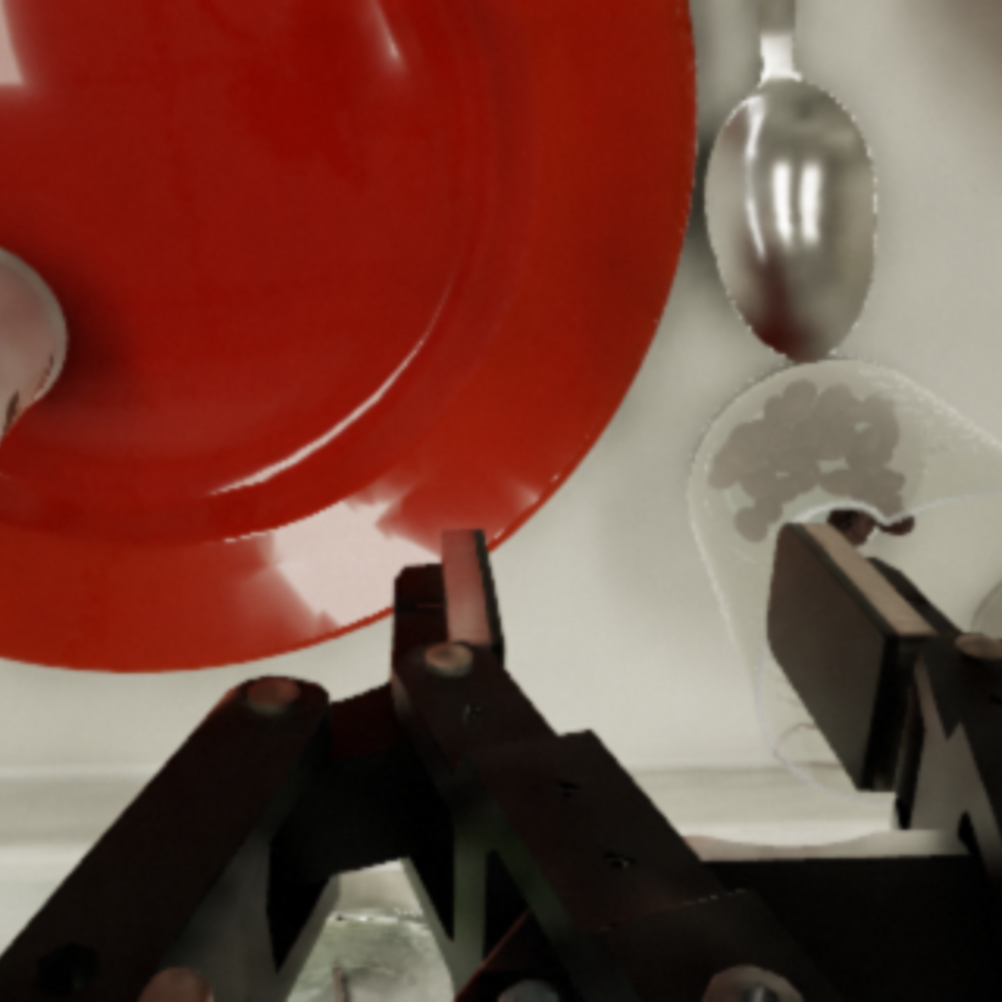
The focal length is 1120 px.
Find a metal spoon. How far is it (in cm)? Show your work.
Position in the image: (818, 270)
Endpoints: (705, 181), (875, 181)
Size in pixels = 875 − 705 = 170 px
True size ≈ 3.9 cm
Depth = focal length × true size ÷ size in pixels = 1120 × 3.9 ÷ 170 = 25.7 cm
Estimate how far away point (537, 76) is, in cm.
23.9
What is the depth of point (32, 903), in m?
0.384
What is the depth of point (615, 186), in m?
0.245
